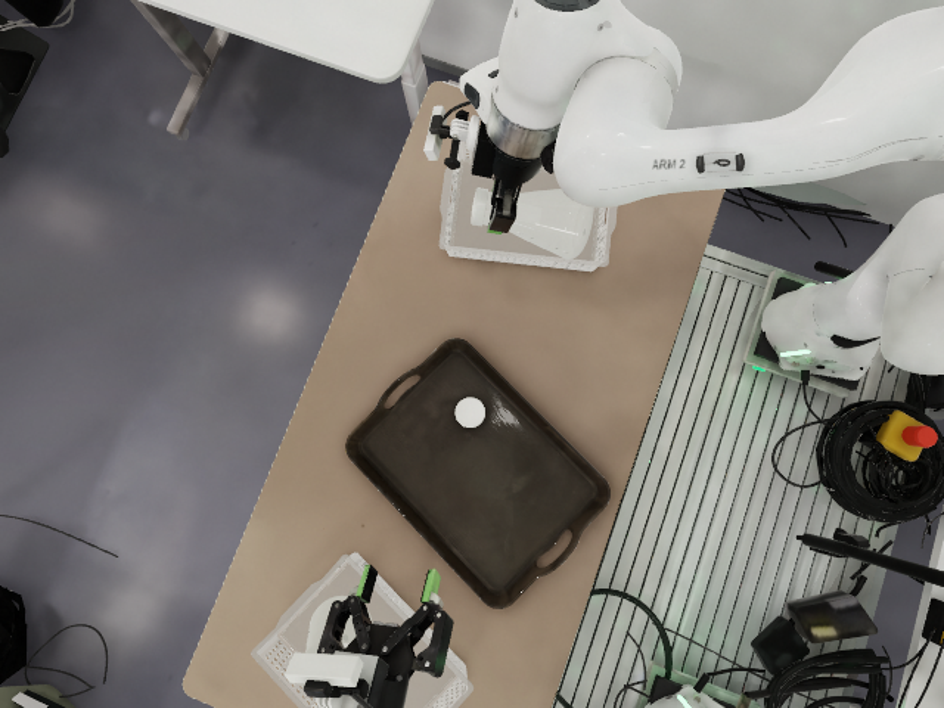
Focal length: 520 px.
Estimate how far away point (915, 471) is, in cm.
101.2
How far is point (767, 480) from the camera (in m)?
1.049
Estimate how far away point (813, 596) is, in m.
1.009
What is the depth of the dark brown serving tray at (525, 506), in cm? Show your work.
Physical size ≈ 29.0 cm
Edge pixels: (418, 532), (538, 412)
Size in pixels = √((538 − 418)² + (532 − 412)²) = 170 px
Distance from the camera = focal length × physical size ÷ size in pixels = 520 × 29.0 ÷ 170 = 88.7 cm
